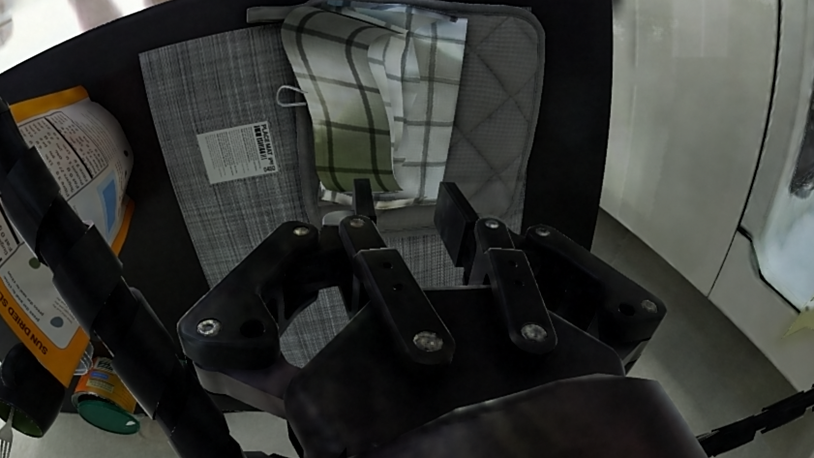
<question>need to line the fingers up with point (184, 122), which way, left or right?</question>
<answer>Left</answer>
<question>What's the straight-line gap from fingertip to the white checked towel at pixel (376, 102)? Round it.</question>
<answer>About 13 centimetres</answer>
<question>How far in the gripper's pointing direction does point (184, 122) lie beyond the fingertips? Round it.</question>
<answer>About 13 centimetres</answer>
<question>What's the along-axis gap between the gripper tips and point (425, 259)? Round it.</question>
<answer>About 16 centimetres</answer>
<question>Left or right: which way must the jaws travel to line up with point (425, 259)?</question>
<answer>Right</answer>
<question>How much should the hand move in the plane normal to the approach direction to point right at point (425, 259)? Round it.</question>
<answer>6 centimetres right, then 15 centimetres down</answer>
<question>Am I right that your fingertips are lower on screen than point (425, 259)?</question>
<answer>No</answer>
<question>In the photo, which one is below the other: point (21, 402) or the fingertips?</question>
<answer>Point (21, 402)</answer>
